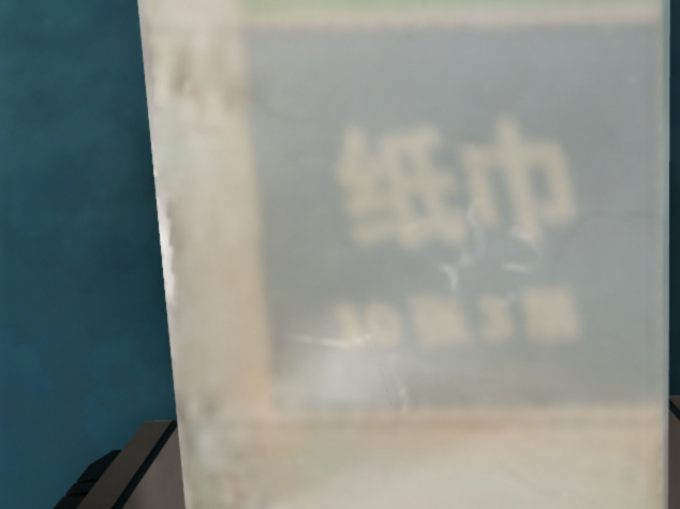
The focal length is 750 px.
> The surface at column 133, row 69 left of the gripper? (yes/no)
yes
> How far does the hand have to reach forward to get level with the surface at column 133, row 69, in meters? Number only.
0.012
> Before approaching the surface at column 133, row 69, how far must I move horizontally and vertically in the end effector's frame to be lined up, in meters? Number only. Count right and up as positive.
-0.056, 0.072
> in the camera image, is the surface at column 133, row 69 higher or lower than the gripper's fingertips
higher
